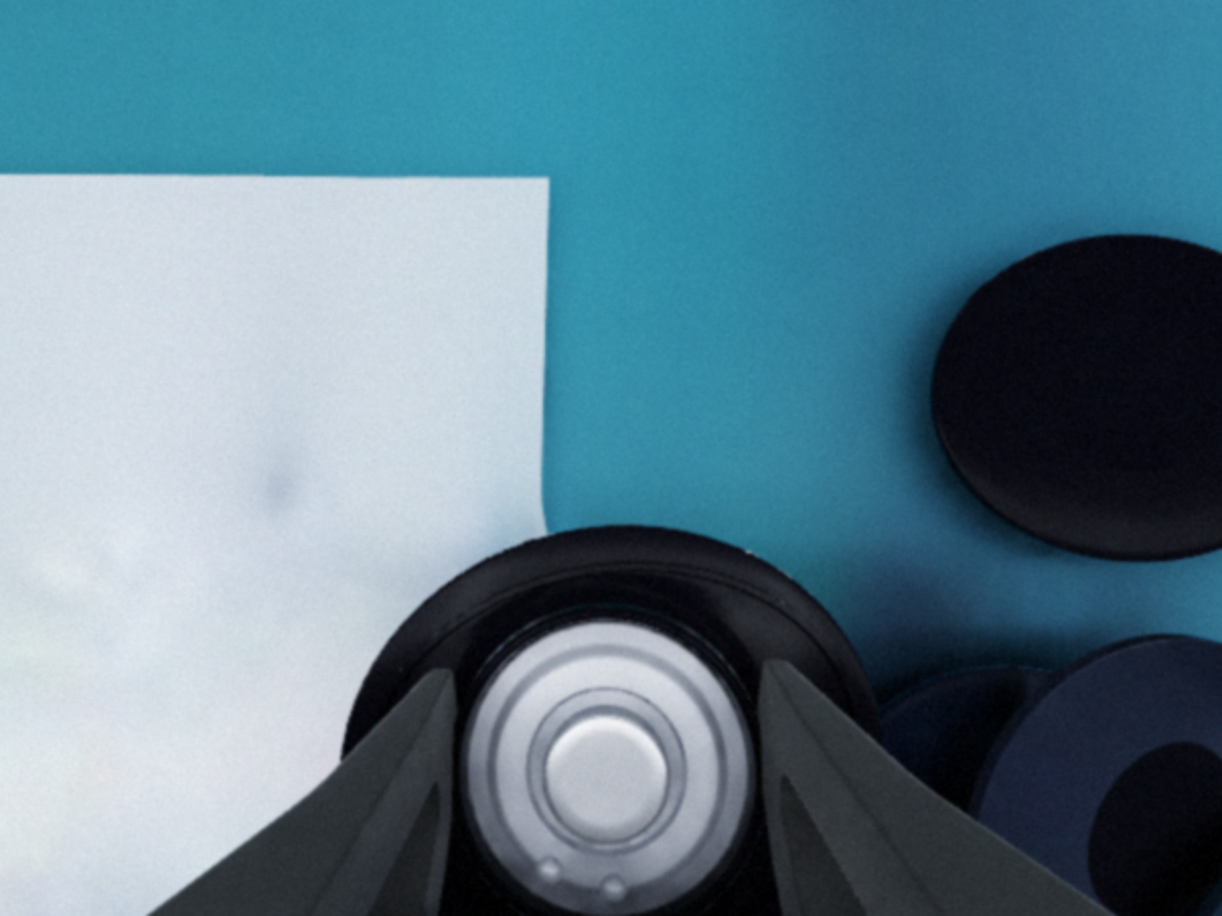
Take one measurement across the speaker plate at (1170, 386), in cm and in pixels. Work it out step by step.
Physical size ≈ 6.9 cm
Opposite edges: (1132, 235), (1132, 563)
Size in pixels = 563 - 235 = 328 px
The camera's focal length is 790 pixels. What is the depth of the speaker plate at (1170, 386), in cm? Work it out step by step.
Depth = focal length × physical size / size in pixels = 790 × 6.9 / 328 = 16.6 cm
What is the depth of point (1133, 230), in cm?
18.2
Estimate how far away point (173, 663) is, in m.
0.17
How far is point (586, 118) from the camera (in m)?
0.19
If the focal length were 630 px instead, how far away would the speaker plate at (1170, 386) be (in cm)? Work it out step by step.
Depth = focal length × physical size / size in pixels = 630 × 6.9 / 328 = 13.3 cm
